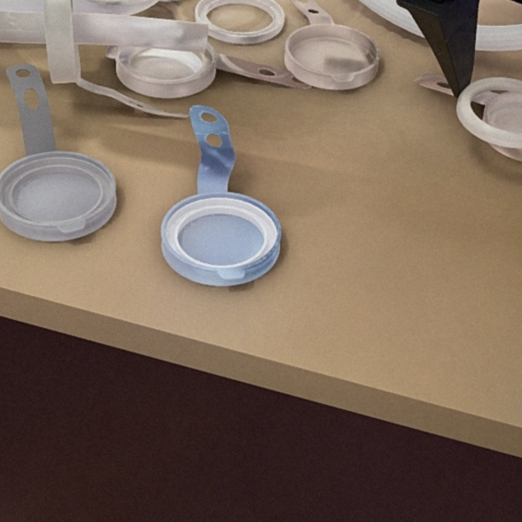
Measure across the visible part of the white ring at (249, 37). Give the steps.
Physical size ≈ 6.0 cm
Edge pixels: (194, 17), (284, 17)
Size in pixels = 284 - 194 = 90 px
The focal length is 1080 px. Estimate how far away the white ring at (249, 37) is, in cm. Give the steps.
Distance = focal length · physical size / size in pixels = 1080 · 6.0 / 90 = 72.0 cm
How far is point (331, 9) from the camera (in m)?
0.749
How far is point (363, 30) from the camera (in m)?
0.734
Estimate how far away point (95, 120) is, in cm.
62.5
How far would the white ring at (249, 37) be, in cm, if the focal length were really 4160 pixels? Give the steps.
Distance = focal length · physical size / size in pixels = 4160 · 6.0 / 90 = 277.3 cm
